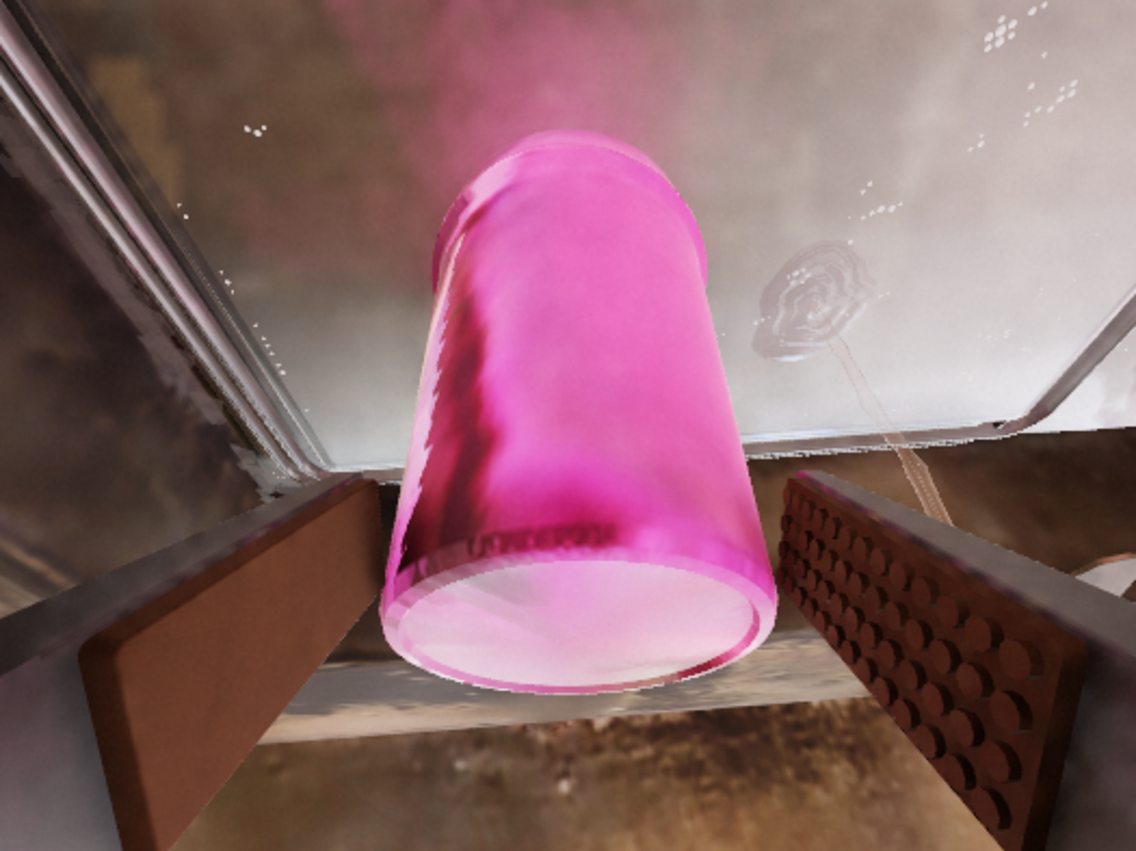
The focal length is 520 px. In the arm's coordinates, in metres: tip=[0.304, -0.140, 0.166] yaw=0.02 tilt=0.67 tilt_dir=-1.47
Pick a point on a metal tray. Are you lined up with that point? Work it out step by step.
Metal tray: at (128, 254)
Going straight down, the gripper lands at: (550, 182)
Gap right in the image ~ -0.175 m
Gap up in the image ~ -0.024 m
Image right, in the arm's axes = (cos(yaw), sin(yaw)) = (cos(0.02), sin(0.02)) = (1.000, 0.020)
Image up, in the arm's axes = (-sin(yaw), cos(yaw)) = (-0.020, 1.000)
Move = gap right * image right + gap up * image up = -0.175 * (1.000, 0.020) + (-0.024) * (-0.020, 1.000) = (-0.175, -0.028) m
Goal = tip + move = (0.304, -0.140) + (-0.175, -0.028) = (0.129, -0.168) m
Distance to move = sqrt((-0.175)**2 + (-0.028)**2) = 0.177 m
Lined up (within 0.02 m)? 0.177 >= 0.02, so no
